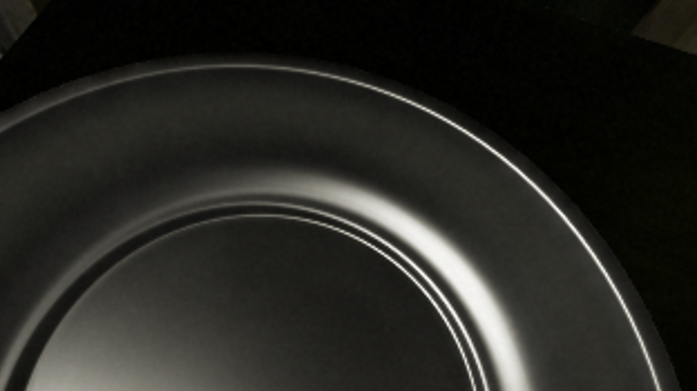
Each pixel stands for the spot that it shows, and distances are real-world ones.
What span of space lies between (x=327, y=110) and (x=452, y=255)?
50 millimetres

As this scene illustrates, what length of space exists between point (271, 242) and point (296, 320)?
0.074ft

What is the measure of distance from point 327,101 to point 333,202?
1.07 inches

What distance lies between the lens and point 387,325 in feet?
0.412

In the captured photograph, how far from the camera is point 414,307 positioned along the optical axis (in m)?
0.130

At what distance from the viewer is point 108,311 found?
116 millimetres

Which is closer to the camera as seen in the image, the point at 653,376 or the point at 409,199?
the point at 653,376

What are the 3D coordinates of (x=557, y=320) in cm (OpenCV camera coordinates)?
(4.9, 3.0, 11.7)

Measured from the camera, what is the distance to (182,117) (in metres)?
0.126

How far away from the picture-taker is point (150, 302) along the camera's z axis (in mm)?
119

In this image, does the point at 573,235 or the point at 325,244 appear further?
the point at 325,244

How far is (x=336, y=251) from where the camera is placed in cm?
13.4

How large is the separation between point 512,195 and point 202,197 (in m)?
0.079

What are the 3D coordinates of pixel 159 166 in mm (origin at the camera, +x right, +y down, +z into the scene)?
(-49, -7, 129)

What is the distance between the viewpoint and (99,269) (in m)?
0.120

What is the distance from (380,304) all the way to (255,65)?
67 millimetres

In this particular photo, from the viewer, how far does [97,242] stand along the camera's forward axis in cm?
12.2

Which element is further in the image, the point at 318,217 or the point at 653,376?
the point at 318,217

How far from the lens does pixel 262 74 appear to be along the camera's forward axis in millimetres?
125

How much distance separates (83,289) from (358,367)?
0.069 meters

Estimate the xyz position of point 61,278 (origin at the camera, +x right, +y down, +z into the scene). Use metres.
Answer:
(-0.069, 0.020, 0.116)
